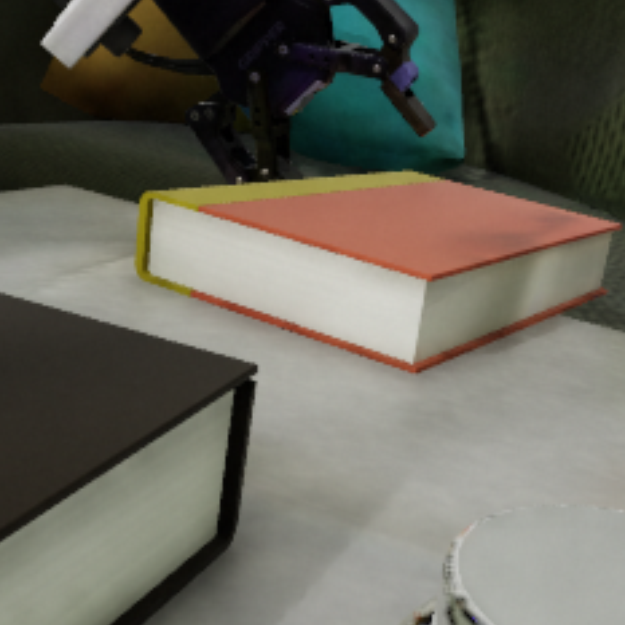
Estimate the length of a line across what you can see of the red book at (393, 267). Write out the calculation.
Actual size ≈ 23.1 cm
Opposite edges: (139, 203), (568, 311)
Size in pixels = sqrt((568 - 139)^2 + (311 - 203)^2) = 442 px
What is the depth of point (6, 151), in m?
0.840
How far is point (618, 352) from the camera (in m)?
0.521
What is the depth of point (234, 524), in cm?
27.4
